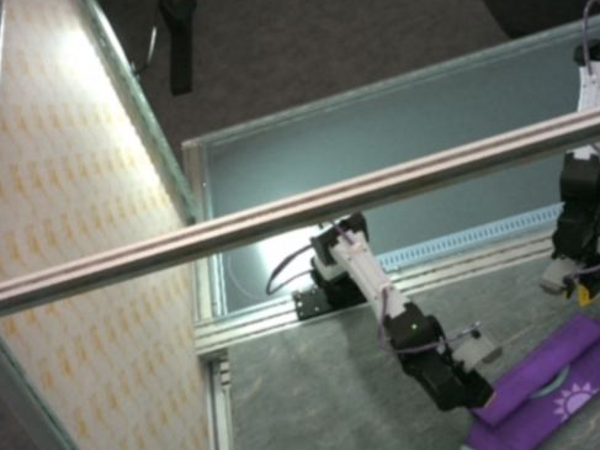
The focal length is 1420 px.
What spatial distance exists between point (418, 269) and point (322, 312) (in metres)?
0.217

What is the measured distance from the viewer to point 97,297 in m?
2.358

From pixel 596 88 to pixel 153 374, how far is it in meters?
0.946

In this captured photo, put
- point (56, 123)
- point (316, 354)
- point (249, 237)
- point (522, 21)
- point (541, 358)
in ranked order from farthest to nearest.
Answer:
point (522, 21) → point (316, 354) → point (541, 358) → point (56, 123) → point (249, 237)

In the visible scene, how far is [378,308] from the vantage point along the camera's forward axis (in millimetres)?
2412

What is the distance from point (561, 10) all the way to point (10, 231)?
85.83 inches

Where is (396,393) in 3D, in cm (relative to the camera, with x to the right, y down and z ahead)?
(18.3, 32.1, 270.5)

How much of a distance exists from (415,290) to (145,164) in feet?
2.048

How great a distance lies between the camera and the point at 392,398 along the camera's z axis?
2699 mm

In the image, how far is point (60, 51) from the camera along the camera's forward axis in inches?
101.29

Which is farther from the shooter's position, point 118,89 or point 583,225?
point 118,89

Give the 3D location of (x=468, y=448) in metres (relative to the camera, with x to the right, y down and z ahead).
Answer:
(0.304, 0.402, 2.566)

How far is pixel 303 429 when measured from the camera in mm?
2712

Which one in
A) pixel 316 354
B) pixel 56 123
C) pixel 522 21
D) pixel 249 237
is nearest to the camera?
pixel 249 237

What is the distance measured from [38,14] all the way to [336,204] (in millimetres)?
1047

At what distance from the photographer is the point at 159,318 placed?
8.929ft

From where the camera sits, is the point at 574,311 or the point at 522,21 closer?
the point at 574,311

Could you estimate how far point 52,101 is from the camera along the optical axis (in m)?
2.424

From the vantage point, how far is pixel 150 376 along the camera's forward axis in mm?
2542

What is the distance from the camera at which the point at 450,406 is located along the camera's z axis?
2.397 m

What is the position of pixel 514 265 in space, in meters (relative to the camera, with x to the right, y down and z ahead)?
(0.428, 0.081, 2.836)

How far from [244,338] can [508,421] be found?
0.613m

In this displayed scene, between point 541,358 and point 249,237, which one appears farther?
point 541,358
